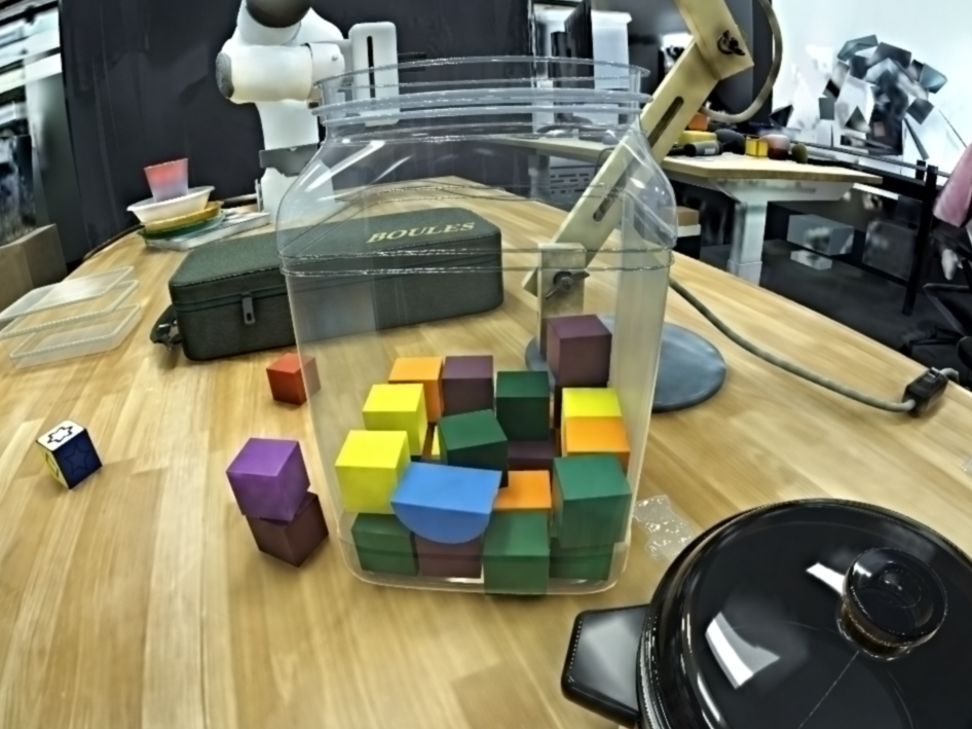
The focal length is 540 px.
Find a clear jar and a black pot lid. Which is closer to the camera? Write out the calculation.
Clear jar: at (505, 322), depth ~ 14.8 cm
Black pot lid: at (872, 649), depth ~ 8.9 cm
Comparison: 8.9 < 14.8
Closer: black pot lid
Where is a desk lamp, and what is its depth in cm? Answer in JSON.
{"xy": [719, 52], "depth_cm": 29.0}
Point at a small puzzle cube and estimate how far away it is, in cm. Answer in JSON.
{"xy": [78, 462], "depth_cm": 26.8}
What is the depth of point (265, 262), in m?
0.415
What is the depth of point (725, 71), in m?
0.295
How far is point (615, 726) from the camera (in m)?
0.150
